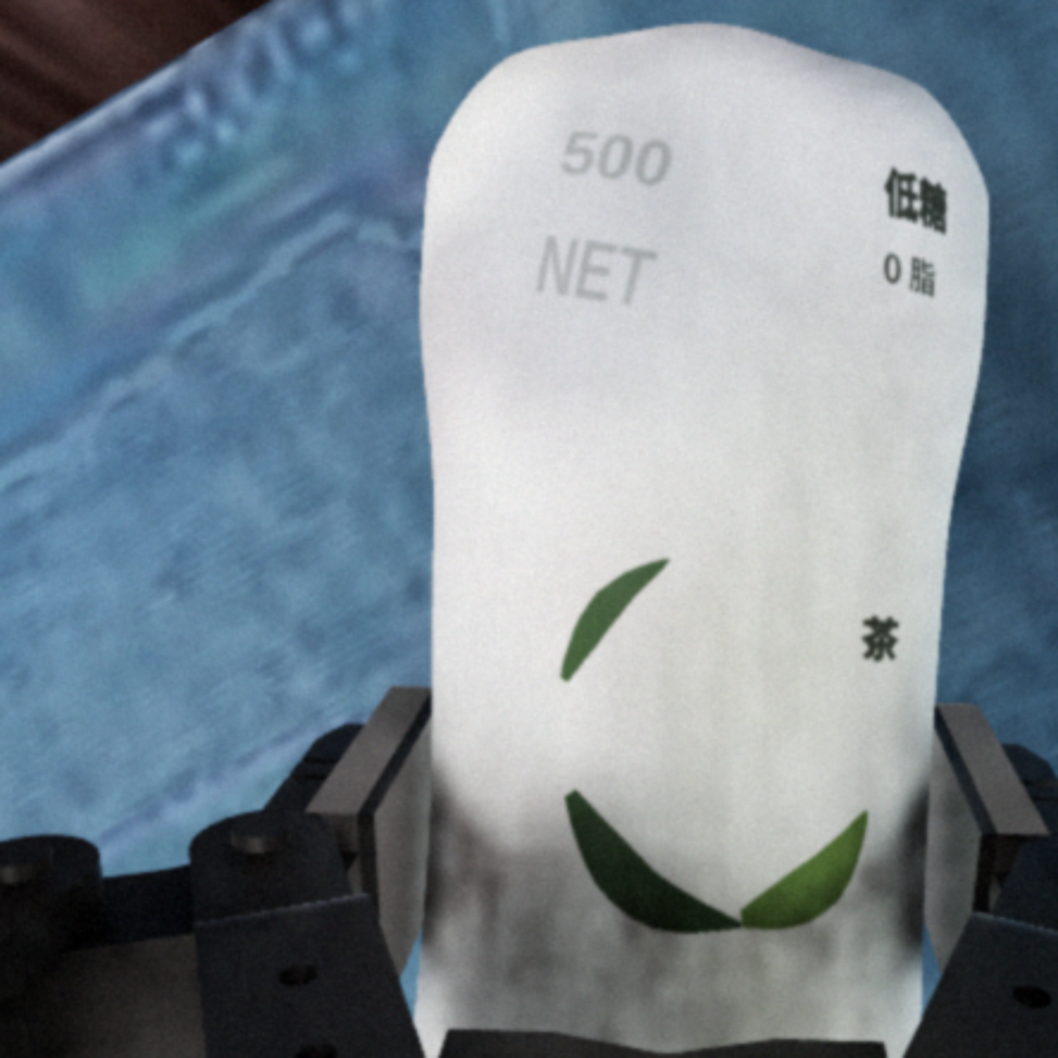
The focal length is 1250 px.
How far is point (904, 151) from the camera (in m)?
0.120
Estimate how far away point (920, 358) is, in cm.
12.3
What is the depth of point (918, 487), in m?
0.126
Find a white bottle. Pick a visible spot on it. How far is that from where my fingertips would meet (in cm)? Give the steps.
Where the fingertips would meet: pixel (682, 775), depth ≈ 15.3 cm
White bottle: pixel (732, 484), depth ≈ 11.6 cm
Forward = object depth − fingertip depth = 11.6 − 15.3 = -3.7 cm
Right of the fingertips ≈ 0.6 cm
Down from the fingertips ≈ -3.1 cm
Total distance = √(forward² + right² + down²) = √((-3.7)² + 0.6² + (-3.1)²) = 4.9 cm
